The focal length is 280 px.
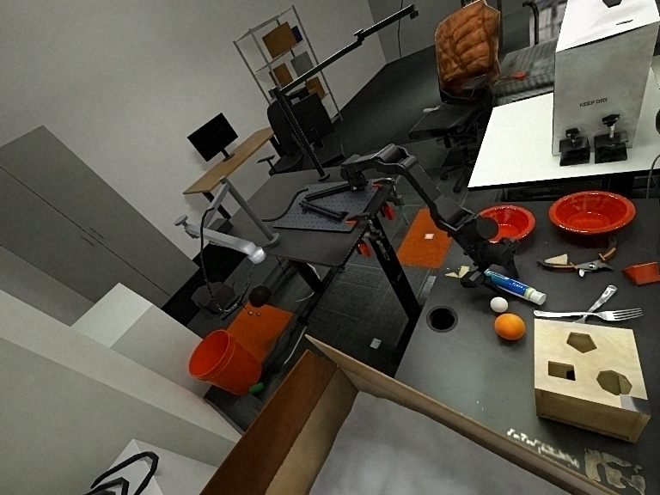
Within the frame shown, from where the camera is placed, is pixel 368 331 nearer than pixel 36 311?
No

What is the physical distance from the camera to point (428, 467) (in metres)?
0.377

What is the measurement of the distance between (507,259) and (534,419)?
1.148 ft

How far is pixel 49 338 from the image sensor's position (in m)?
1.000

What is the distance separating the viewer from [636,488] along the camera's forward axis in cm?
45.6

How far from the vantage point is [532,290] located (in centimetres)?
71.9

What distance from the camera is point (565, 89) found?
101.4 cm

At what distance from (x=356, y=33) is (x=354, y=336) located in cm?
157.0

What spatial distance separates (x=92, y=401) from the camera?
2.989 ft

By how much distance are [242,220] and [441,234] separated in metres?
1.408

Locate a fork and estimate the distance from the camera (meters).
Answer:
(604, 316), 0.631 meters

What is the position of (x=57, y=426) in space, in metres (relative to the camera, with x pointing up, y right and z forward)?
(-0.545, -0.830, 0.852)

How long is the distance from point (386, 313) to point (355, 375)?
52.24 inches

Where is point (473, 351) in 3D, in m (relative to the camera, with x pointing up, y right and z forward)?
(-0.264, 0.365, 0.714)

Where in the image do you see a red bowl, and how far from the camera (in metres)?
(575,208), 0.848 metres

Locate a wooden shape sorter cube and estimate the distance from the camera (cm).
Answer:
[600,395], 45.0 cm

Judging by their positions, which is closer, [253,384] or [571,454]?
[571,454]

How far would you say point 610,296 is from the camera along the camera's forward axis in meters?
0.659

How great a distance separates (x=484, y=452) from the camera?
367 mm

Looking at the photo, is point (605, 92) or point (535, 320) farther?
point (605, 92)

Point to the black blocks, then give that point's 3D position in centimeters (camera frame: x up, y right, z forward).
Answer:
(579, 146), at (38.5, 95.3, 106.9)

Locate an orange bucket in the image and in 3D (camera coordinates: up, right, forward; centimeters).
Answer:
(213,365), at (-81.0, -79.8, 192.0)

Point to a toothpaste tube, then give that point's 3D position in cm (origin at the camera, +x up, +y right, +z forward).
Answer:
(535,297), at (-12.7, 51.9, 70.6)
